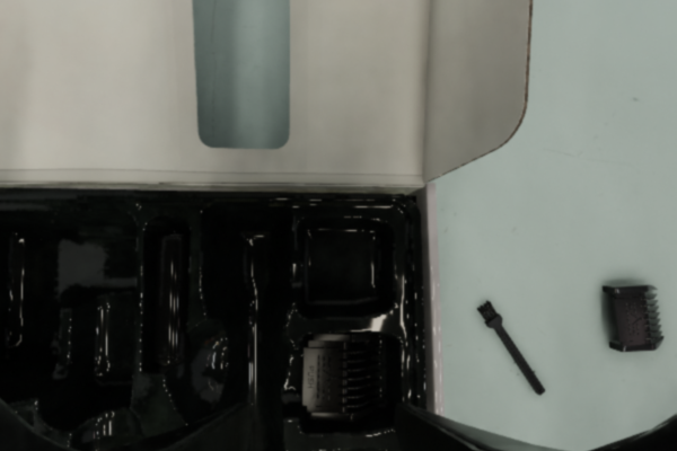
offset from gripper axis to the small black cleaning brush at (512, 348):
Right by 14.4 cm, down by 4.5 cm.
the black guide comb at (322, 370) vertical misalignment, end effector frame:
Down by 1.8 cm.
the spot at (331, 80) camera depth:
13.6 cm.
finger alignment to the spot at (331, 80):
Right by 0.4 cm, up by 13.3 cm.
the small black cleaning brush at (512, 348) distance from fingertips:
17.2 cm.
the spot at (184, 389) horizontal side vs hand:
Left.
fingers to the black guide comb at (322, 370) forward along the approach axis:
3.5 cm.
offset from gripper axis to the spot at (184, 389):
Left by 7.5 cm, down by 2.4 cm.
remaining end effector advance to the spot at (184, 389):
2.8 cm.
